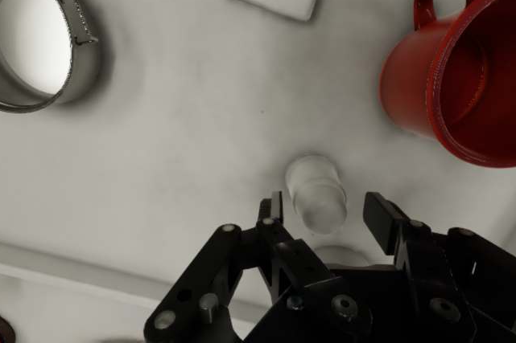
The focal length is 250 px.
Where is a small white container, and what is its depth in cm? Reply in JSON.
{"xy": [311, 195], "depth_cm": 15.7}
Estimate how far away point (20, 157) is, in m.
0.226
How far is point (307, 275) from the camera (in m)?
0.080
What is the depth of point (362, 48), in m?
0.187
